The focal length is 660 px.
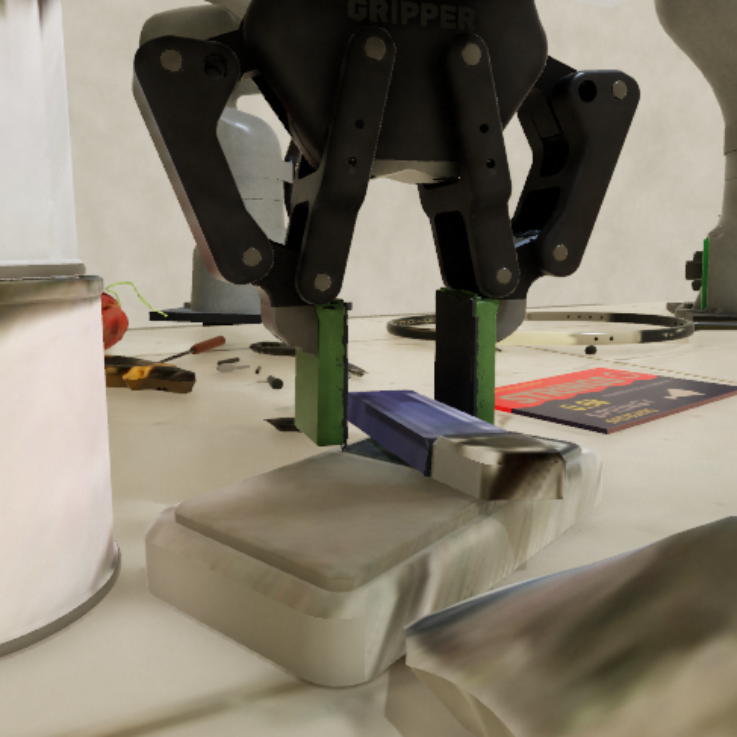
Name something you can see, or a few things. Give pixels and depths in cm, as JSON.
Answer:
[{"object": "blue lighter", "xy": [442, 441], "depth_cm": 15.4}]

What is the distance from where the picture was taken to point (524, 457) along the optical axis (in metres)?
0.143

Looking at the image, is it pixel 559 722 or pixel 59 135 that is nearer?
pixel 559 722

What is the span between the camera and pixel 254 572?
0.119 meters

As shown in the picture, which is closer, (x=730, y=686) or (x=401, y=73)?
(x=730, y=686)

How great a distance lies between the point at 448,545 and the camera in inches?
5.16

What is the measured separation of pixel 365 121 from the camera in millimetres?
158

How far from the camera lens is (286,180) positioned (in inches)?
33.56

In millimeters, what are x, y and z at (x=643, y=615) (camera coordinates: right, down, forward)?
(34, 31, 87)

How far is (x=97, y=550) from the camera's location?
0.443ft

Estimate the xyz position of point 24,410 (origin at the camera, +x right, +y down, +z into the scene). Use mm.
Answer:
(-62, 8, 114)

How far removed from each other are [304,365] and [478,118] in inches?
3.13

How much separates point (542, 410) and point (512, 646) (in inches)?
8.32

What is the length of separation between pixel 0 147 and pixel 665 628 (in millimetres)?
124

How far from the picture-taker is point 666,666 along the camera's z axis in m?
0.078

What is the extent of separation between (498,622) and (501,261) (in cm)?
10.5

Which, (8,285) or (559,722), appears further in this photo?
(8,285)

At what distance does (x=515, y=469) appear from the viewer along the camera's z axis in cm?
14.2
